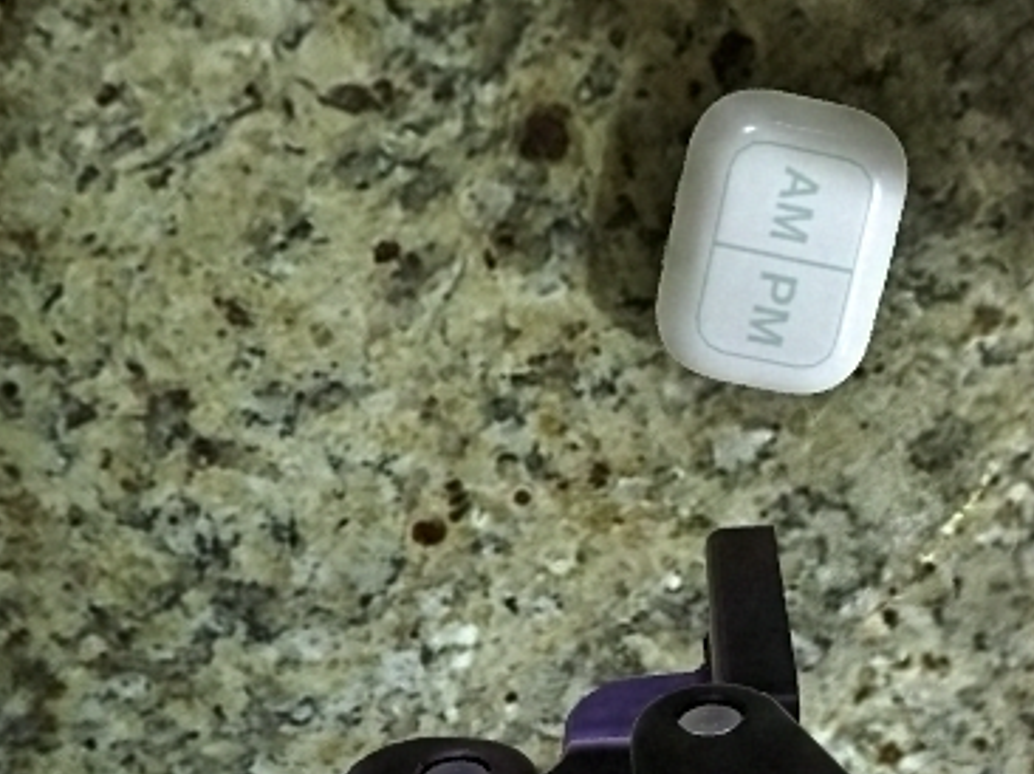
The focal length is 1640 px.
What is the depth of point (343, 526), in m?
0.363
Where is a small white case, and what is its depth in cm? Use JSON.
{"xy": [795, 289], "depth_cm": 32.7}
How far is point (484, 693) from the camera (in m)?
0.379
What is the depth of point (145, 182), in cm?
33.5
